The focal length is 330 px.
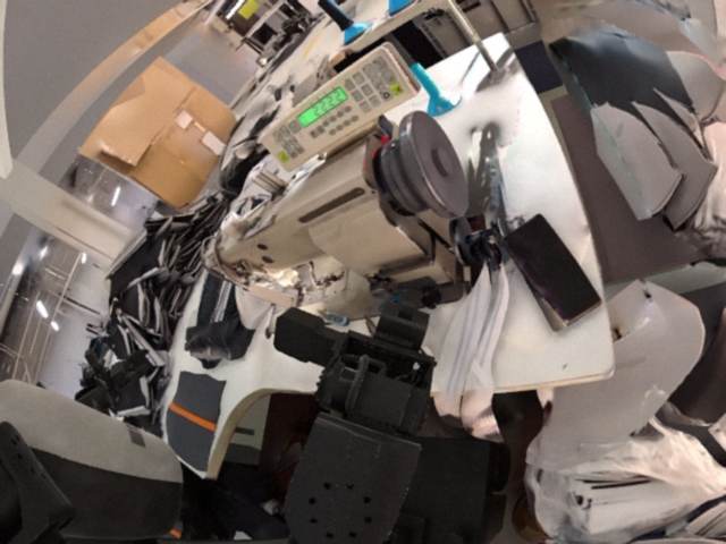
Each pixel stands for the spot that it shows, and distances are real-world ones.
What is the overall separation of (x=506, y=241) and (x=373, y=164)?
230mm

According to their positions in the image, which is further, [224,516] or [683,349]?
[224,516]

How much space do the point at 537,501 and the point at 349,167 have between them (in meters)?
0.589

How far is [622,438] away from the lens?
0.305 metres

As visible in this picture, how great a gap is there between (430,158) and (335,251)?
0.190m

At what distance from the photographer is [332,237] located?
17.17 inches

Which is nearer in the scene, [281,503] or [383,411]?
[383,411]

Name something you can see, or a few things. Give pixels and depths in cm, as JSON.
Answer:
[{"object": "black phone", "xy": [566, 279], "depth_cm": 36.6}, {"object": "dark grey fabric panel", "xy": [190, 431], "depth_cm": 86.7}, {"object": "sewing machine hand wheel", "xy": [411, 171], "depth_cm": 32.4}]

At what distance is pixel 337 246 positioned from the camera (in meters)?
0.451

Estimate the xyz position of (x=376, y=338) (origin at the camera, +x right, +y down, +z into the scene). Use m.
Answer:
(0.014, 0.070, 0.341)

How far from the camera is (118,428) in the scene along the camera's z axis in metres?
0.358

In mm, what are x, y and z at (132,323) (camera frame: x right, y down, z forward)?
(-1104, 247, 1283)

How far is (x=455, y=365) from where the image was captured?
432 millimetres

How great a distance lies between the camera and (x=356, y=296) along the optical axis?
0.632m

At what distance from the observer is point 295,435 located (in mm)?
1205

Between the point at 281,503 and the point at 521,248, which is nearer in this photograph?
the point at 521,248

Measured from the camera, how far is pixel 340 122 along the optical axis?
374mm

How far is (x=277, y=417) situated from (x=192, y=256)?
855 millimetres
